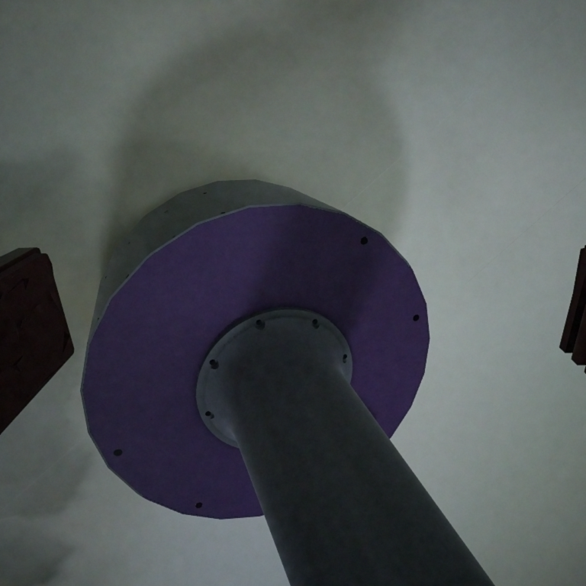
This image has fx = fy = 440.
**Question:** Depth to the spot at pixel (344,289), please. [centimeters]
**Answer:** About 66.7 cm from the camera.

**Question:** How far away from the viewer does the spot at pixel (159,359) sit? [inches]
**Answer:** It's 24.0 in away.

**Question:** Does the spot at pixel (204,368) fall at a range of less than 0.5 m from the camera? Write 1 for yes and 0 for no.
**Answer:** 0

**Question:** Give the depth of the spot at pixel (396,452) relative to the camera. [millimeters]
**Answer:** Roughly 457 mm.

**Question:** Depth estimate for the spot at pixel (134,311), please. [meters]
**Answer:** Close to 0.575 m.

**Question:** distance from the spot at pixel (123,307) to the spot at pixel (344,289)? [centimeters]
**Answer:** 31.7 cm or so.

